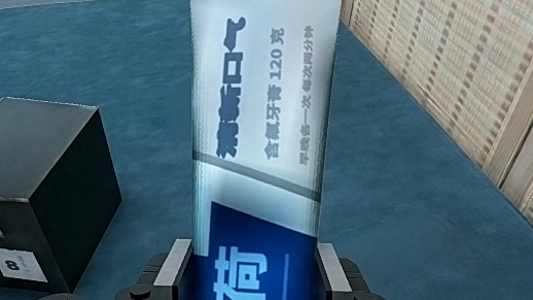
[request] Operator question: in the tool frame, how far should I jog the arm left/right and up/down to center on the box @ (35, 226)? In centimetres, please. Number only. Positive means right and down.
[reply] -14.1, 3.2
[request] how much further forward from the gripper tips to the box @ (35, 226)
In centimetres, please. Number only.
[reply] 13.5
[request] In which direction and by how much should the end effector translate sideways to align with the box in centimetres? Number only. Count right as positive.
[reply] -14.1
